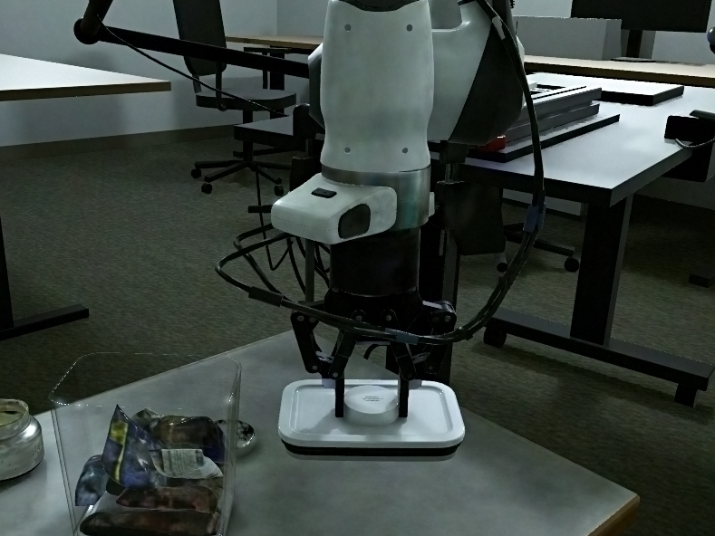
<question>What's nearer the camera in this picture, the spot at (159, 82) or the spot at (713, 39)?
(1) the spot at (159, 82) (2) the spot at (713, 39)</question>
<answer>(2)</answer>
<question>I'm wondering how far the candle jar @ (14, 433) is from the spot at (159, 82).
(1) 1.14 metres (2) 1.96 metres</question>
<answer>(1)</answer>
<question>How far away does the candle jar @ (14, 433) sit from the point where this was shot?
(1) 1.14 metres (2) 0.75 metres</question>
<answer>(2)</answer>
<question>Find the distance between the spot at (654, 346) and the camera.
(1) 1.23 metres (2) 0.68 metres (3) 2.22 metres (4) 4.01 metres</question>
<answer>(3)</answer>
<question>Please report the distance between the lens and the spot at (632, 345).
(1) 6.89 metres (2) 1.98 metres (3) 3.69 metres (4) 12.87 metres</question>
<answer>(2)</answer>
